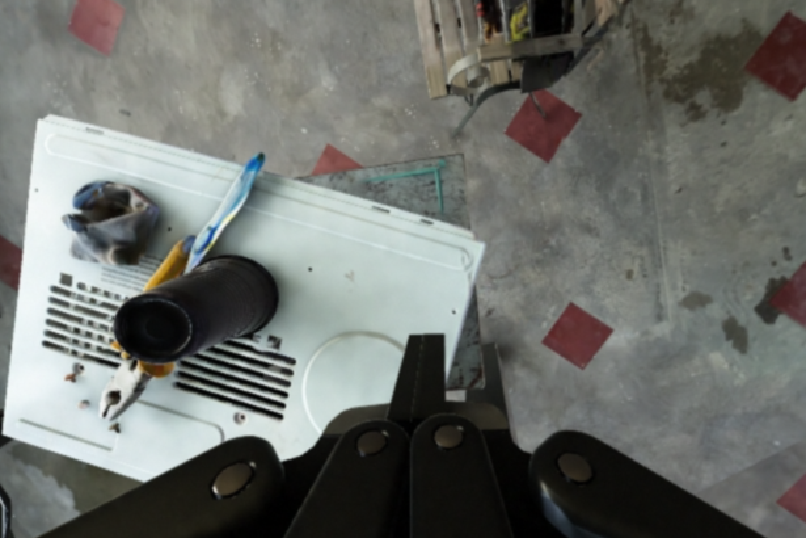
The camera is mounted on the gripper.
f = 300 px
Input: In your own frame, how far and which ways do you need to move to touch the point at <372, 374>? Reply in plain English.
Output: 64 mm to the left, 114 mm down and 166 mm forward.
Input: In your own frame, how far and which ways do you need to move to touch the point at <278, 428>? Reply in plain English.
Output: 162 mm to the left, 174 mm down and 165 mm forward.
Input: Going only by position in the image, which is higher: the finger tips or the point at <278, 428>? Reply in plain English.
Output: The finger tips are higher in the image.
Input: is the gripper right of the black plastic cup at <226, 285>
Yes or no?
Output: Yes.
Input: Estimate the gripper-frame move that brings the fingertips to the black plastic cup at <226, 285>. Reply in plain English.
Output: You'd move 161 mm to the left, 15 mm down and 132 mm forward.
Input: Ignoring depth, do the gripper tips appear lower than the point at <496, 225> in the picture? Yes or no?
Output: Yes.
